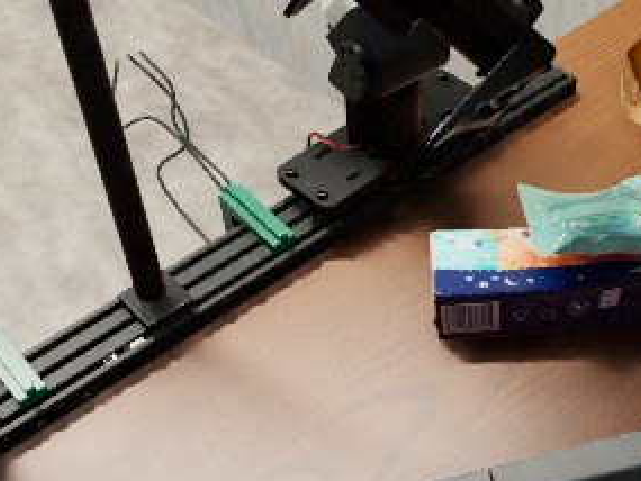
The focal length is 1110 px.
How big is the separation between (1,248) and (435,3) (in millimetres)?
1560

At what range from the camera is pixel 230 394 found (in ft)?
2.77

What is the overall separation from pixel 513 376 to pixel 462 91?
0.29 metres

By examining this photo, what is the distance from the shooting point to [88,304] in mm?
1934

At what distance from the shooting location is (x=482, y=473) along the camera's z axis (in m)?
0.45

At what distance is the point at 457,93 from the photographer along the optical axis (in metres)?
1.00

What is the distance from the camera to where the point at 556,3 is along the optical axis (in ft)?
5.28

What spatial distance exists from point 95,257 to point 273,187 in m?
0.35

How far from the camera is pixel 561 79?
3.470 ft

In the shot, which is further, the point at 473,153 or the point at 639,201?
the point at 473,153

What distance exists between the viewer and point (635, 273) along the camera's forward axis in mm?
813

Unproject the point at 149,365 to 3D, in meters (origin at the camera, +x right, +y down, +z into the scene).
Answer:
(-0.132, 0.097, 0.872)

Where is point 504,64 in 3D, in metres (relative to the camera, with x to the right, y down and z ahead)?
(0.099, -0.095, 0.595)

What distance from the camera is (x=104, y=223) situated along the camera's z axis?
207.2 centimetres

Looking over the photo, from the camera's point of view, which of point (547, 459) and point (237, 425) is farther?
point (237, 425)

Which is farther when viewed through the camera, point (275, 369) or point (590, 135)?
point (590, 135)

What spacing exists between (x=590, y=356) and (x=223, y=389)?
28.2 cm
